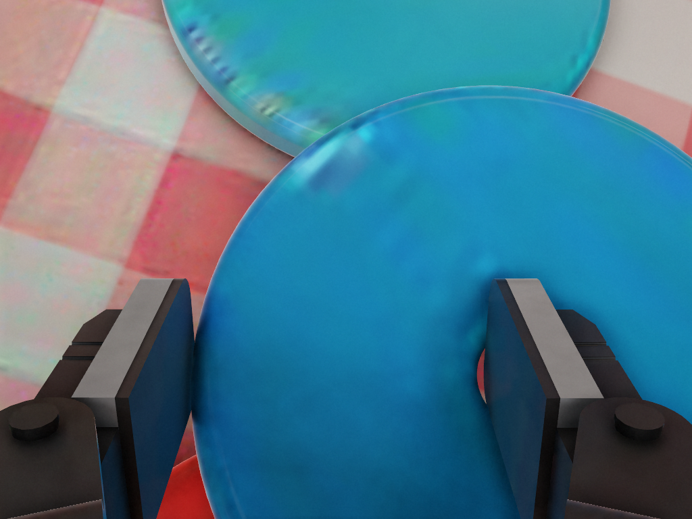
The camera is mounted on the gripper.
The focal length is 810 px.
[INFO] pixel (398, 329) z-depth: 5.2 in
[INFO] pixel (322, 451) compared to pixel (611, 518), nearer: Pixel (611, 518)
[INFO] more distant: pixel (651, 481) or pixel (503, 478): Pixel (503, 478)
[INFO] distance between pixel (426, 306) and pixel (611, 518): 2.7 in
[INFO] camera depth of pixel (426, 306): 5.2 in
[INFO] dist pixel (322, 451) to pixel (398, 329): 0.9 in
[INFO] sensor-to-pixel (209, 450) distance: 4.9 in
